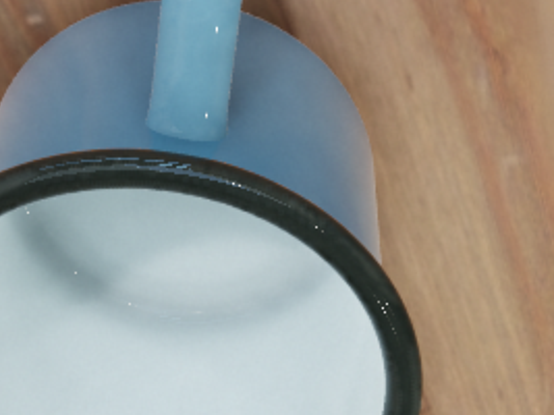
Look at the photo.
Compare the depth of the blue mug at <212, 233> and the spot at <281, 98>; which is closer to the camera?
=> spot at <281, 98>
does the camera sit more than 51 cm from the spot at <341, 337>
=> No.
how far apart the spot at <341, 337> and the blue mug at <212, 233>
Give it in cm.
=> 4.3
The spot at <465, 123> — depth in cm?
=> 26.6
